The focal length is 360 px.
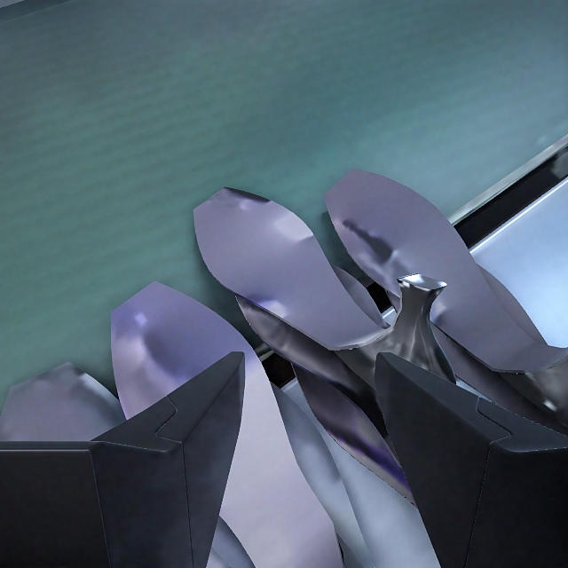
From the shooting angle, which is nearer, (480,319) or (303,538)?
(303,538)

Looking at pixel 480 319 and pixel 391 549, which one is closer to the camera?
pixel 391 549

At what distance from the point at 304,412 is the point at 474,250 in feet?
0.566

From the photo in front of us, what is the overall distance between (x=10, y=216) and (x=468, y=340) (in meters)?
0.363

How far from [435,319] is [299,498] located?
0.450 ft

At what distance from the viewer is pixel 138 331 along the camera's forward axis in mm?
224

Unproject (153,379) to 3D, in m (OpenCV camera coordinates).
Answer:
(-0.076, 0.056, 0.209)

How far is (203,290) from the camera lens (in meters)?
0.271

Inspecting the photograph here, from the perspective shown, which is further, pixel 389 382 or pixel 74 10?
pixel 74 10

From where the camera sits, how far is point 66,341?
0.253 meters

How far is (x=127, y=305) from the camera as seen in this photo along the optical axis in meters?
0.233

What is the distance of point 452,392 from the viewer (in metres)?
0.077

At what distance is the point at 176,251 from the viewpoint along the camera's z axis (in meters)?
0.285

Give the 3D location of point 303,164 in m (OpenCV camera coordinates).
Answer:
(0.017, -0.109, 0.327)

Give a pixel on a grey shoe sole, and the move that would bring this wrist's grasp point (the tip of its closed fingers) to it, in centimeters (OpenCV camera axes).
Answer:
(279, 246), offset (-1.2, -5.3, 15.2)

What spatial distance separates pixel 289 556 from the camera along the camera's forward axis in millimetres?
179

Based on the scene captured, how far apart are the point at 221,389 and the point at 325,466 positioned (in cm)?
15.0

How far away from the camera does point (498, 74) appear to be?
1.269 ft
